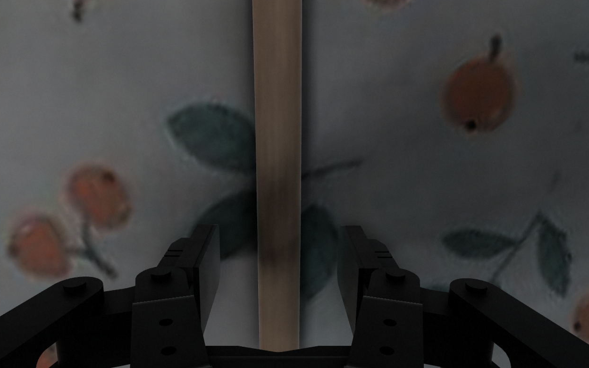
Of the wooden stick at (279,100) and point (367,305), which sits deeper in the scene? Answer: The wooden stick at (279,100) is further.
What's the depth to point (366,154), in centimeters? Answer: That's 16.4 cm.
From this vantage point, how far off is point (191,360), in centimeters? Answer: The depth is 7.4 cm.
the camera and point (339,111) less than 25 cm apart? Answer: yes
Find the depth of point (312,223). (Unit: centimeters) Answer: It's about 17.0 cm away.
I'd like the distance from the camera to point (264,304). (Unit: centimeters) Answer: Roughly 16.4 cm from the viewpoint.
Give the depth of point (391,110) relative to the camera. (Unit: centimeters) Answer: Approximately 16.1 cm.
